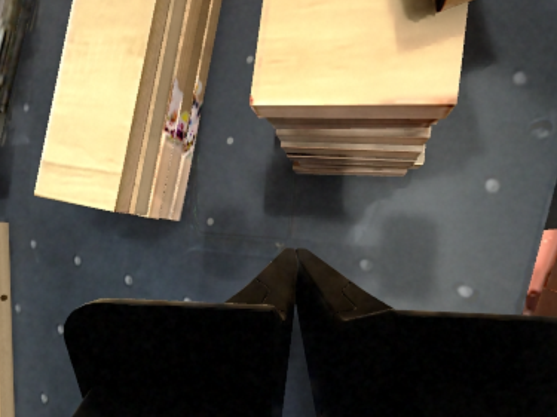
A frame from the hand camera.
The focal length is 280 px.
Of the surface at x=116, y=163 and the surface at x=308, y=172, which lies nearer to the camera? surface at x=116, y=163
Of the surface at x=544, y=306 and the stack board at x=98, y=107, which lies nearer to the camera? stack board at x=98, y=107
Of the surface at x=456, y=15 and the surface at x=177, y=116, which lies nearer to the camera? surface at x=456, y=15
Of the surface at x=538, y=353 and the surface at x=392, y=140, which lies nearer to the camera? surface at x=538, y=353
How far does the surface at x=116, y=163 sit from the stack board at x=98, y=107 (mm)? 52
